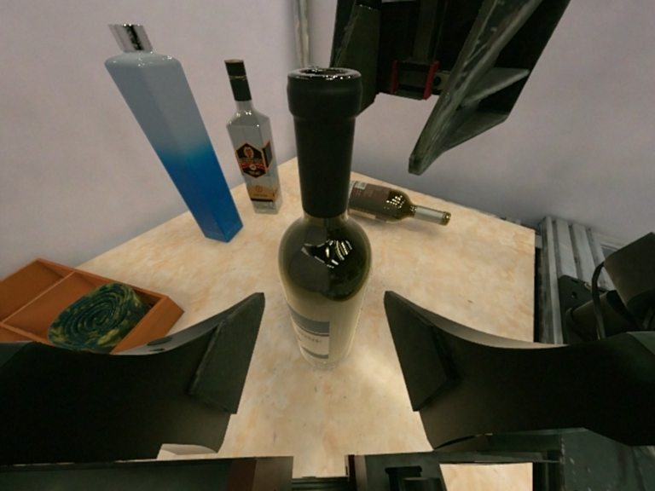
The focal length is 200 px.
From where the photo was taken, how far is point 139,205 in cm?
43.9

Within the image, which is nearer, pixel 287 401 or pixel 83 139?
pixel 287 401

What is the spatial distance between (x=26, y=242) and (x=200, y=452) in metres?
0.518

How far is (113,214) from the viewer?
410 mm

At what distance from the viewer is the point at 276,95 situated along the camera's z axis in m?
0.593

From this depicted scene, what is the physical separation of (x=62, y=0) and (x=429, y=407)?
1.990ft

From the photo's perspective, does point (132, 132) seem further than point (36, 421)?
Yes

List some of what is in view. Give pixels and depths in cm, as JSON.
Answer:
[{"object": "dark wine bottle", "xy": [329, 294], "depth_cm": 13.1}, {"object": "blue square bottle", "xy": [188, 153], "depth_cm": 29.6}, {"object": "clear bottle", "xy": [257, 129], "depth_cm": 35.4}]

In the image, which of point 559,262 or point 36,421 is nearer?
point 36,421

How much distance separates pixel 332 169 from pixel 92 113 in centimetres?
49.7

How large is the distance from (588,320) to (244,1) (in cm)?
84.6

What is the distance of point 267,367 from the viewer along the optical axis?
0.873ft

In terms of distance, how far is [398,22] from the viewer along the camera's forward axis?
13.1 centimetres

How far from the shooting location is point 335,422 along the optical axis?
0.751 feet

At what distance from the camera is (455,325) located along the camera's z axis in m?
0.084

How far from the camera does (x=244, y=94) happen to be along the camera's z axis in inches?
13.19

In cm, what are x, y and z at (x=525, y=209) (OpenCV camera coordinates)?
(49.8, -9.1, 50.8)

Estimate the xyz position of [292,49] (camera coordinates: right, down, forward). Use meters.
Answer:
(-0.100, -0.555, 0.574)
